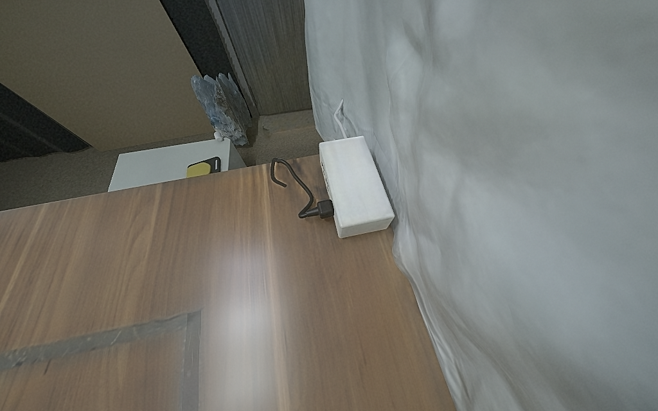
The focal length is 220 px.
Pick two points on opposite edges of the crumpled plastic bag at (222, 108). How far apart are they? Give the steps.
Physical size ~ 25.4 cm
Endpoints: (207, 117), (242, 98)
Size in pixels = sqrt((242 - 207)**2 + (117 - 98)**2) = 40 px
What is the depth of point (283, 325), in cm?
25.7
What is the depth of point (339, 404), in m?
0.22
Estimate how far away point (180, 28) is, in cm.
106.8
